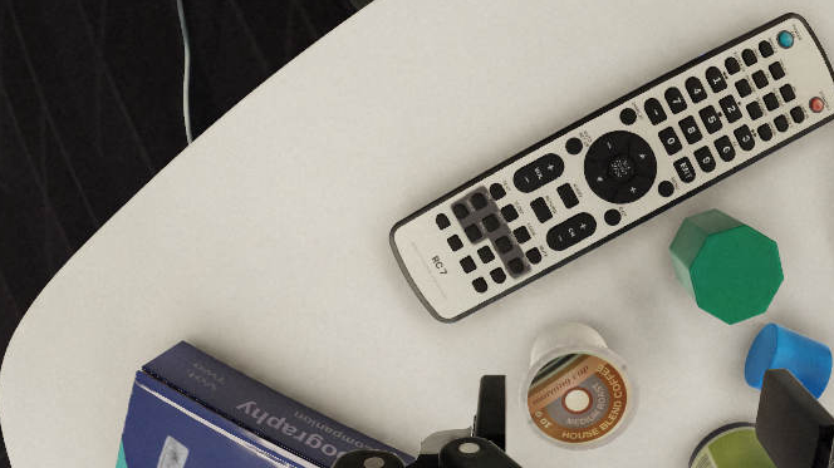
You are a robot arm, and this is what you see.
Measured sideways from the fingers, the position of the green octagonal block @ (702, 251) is 4 cm right.
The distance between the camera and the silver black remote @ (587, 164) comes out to 24 cm.
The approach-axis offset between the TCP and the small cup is 6 cm.
